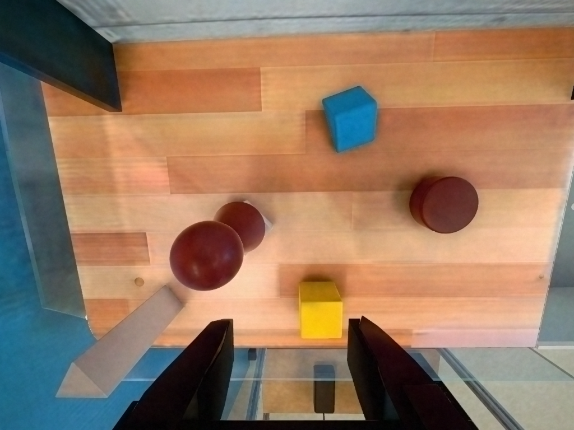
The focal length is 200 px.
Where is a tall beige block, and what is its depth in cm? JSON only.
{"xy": [86, 371], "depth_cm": 9.9}
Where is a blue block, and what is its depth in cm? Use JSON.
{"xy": [346, 107], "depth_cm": 12.9}
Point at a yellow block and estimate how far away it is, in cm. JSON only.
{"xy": [328, 316], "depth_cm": 13.9}
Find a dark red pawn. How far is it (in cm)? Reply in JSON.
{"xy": [202, 263], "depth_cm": 7.5}
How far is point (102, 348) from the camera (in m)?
0.109
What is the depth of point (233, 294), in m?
0.170
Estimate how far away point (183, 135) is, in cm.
14.9
